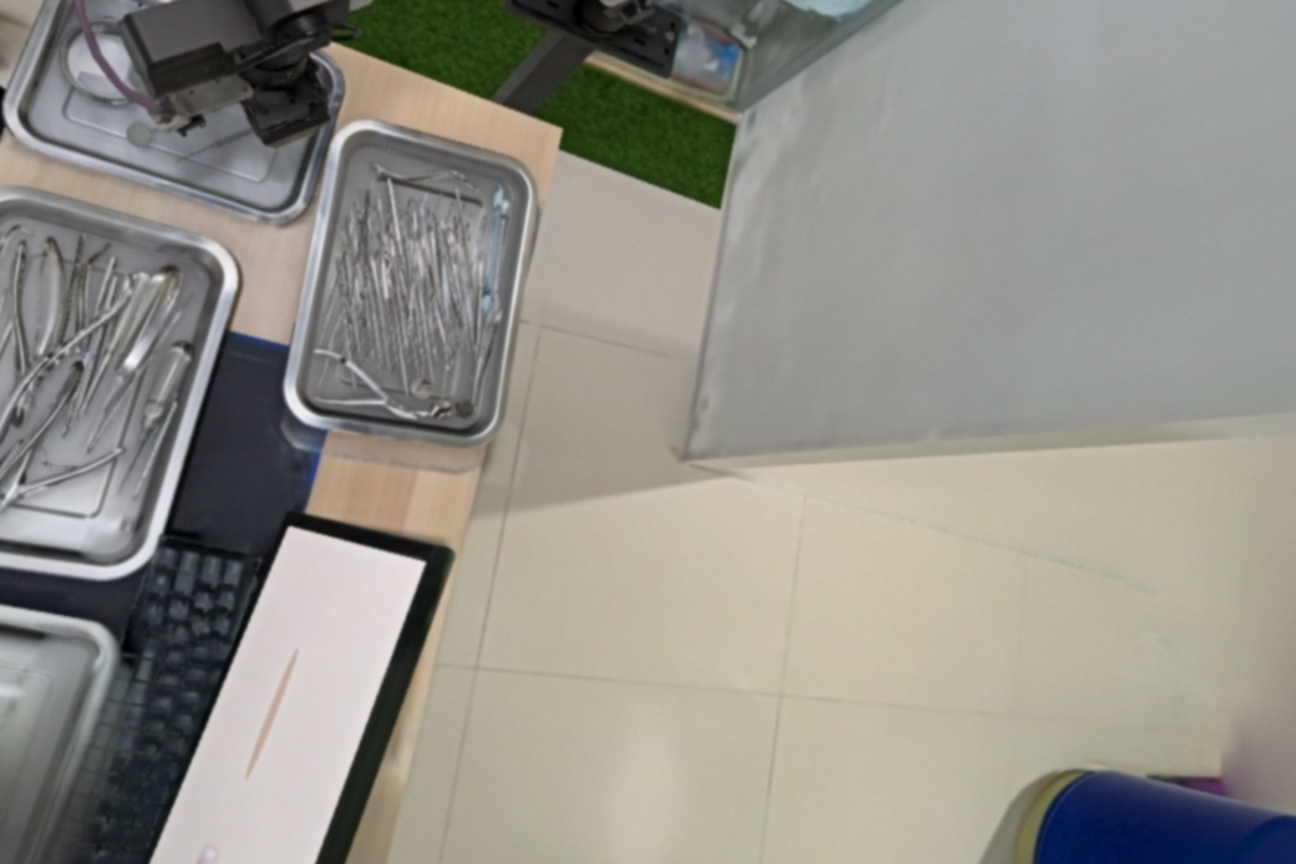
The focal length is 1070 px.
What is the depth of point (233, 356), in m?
1.02
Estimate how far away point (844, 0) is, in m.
1.83
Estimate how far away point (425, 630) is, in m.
0.74
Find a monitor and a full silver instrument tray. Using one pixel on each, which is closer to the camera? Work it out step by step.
Monitor: at (350, 662), depth ≈ 77.2 cm
Full silver instrument tray: at (469, 434), depth ≈ 110.5 cm
Comparison: 77.2 < 110.5
Closer: monitor
